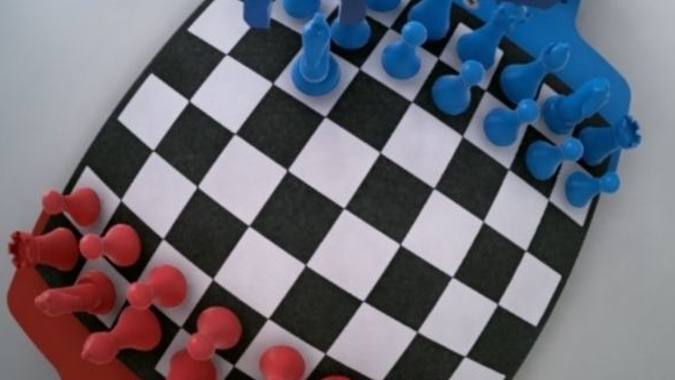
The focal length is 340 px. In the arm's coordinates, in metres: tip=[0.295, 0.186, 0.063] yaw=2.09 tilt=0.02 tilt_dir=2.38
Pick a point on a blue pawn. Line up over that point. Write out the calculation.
Blue pawn: pixel (580, 181)
Going straight down, the gripper lands at: (290, 78)
Gap right in the image ~ 0.110 m
Gap up in the image ~ -0.034 m
Image right, in the arm's axes = (cos(yaw), sin(yaw)) = (cos(2.09), sin(2.09)) = (-0.496, 0.868)
Image up, in the arm's axes = (-sin(yaw), cos(yaw)) = (-0.868, -0.496)
Move = gap right * image right + gap up * image up = 0.110 * (-0.496, 0.868) + (-0.034) * (-0.868, -0.496) = (-0.025, 0.112) m
Target = tip + move = (0.295, 0.186) + (-0.025, 0.112) = (0.270, 0.298) m
Distance to move = sqrt((-0.025)**2 + 0.112**2) = 0.115 m
Lined up before the move (within 0.02 m)? 0.115 >= 0.02, so no
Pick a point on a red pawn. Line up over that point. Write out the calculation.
Red pawn: pixel (116, 244)
Going straight down, the gripper lands at: (290, 78)
Gap right in the image ~ -0.051 m
Gap up in the image ~ -0.061 m
Image right, in the arm's axes = (cos(yaw), sin(yaw)) = (cos(2.09), sin(2.09)) = (-0.496, 0.868)
Image up, in the arm's axes = (-sin(yaw), cos(yaw)) = (-0.868, -0.496)
Move = gap right * image right + gap up * image up = -0.051 * (-0.496, 0.868) + (-0.061) * (-0.868, -0.496) = (0.078, -0.014) m
Target = tip + move = (0.295, 0.186) + (0.078, -0.014) = (0.373, 0.172) m
Distance to move = sqrt(0.078**2 + (-0.014)**2) = 0.079 m
Lined up before the move (within 0.02 m)? 0.079 >= 0.02, so no
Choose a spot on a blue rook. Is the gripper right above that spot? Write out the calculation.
Blue rook: pixel (595, 150)
Going straight down, the gripper lands at: (290, 78)
Gap right in the image ~ 0.120 m
Gap up in the image ~ -0.021 m
Image right, in the arm's axes = (cos(yaw), sin(yaw)) = (cos(2.09), sin(2.09)) = (-0.496, 0.868)
Image up, in the arm's axes = (-sin(yaw), cos(yaw)) = (-0.868, -0.496)
Move = gap right * image right + gap up * image up = 0.120 * (-0.496, 0.868) + (-0.021) * (-0.868, -0.496) = (-0.041, 0.115) m
Target = tip + move = (0.295, 0.186) + (-0.041, 0.115) = (0.254, 0.301) m
Distance to move = sqrt((-0.041)**2 + 0.115**2) = 0.122 m
Lined up (within 0.02 m)? 0.122 >= 0.02, so no
